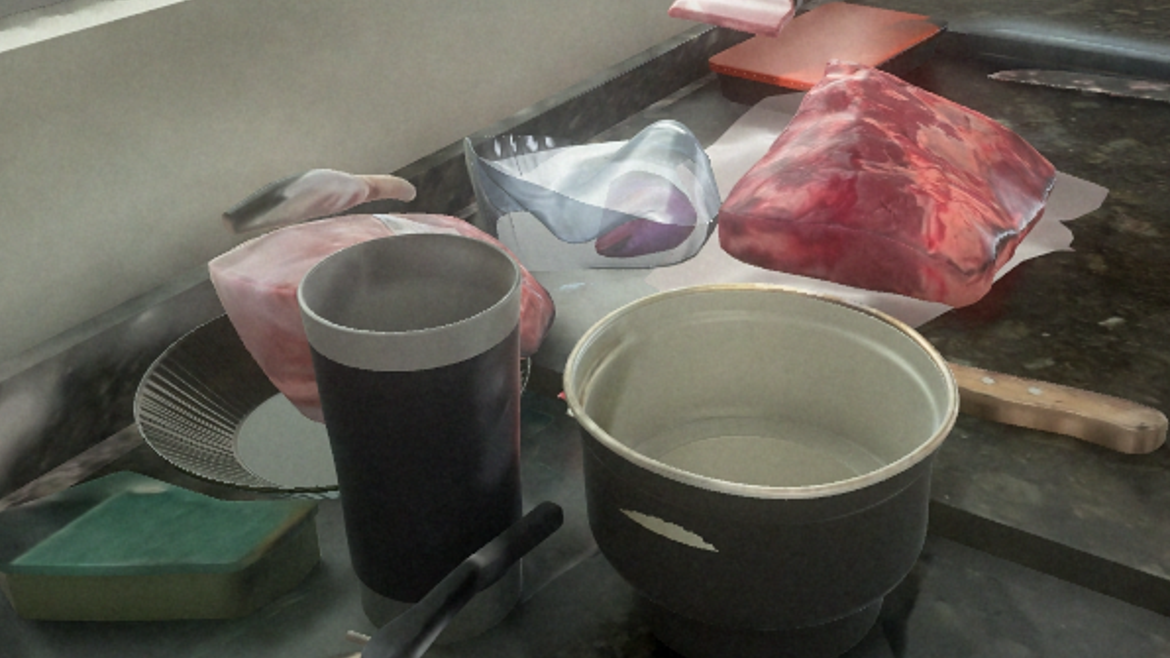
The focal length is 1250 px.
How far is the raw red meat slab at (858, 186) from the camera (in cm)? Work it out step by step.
Physical span ≈ 19.2 cm
Edge pixels: (769, 148), (1014, 253)
Apparent span = √((1014 − 769)² + (253 − 148)²) = 267 px
Depth = focal length × physical span / apparent span = 1250 × 19.2 / 267 = 89.9 cm
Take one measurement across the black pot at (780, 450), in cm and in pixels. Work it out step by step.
Physical span ≈ 16.1 cm
Edge pixels: (579, 430), (928, 522)
Apparent span = √((928 − 579)² + (522 − 430)²) = 361 px
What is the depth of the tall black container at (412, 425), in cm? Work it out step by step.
Physical span ≈ 8.6 cm
Edge pixels: (330, 442), (520, 403)
Apparent span = √((520 − 330)² + (442 − 403)²) = 194 px
Depth = focal length × physical span / apparent span = 1250 × 8.6 / 194 = 55.4 cm
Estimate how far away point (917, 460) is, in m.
0.52
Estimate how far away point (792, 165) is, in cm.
89.8
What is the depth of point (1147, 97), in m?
1.20
